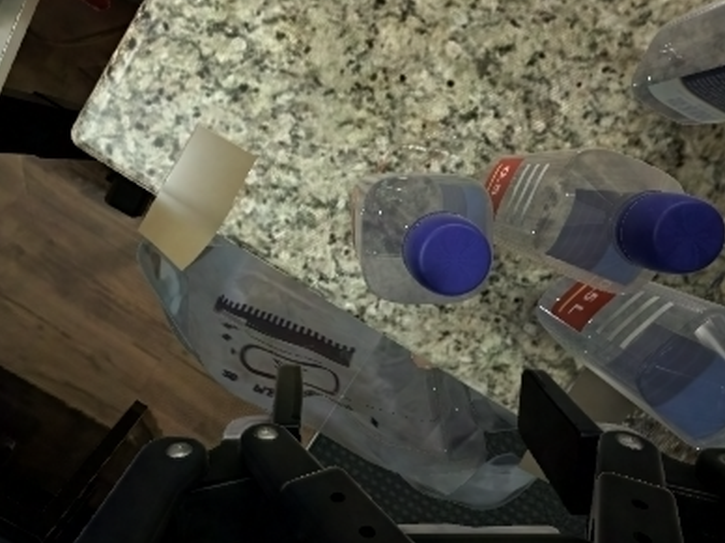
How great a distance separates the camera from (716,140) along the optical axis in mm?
367

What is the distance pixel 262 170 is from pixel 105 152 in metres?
0.11

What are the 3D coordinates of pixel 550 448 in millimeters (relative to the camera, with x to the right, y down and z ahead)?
(50, 47, 146)

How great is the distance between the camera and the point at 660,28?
1.142 feet

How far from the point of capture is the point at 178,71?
331 mm

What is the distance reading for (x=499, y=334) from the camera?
0.39 m

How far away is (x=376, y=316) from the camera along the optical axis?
377 mm

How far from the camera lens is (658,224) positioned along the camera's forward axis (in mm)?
188

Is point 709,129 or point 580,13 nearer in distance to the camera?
point 580,13

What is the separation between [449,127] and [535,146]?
0.06m

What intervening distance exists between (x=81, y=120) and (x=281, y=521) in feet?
1.11

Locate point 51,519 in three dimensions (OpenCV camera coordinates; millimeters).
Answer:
(-548, 427, 877)

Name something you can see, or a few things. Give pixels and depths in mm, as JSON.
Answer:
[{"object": "blue capped water bottle", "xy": [703, 370], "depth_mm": 241}]

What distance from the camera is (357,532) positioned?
0.08m

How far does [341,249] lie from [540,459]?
0.767ft

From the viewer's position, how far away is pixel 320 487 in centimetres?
9.1

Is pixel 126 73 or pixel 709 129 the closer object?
pixel 126 73
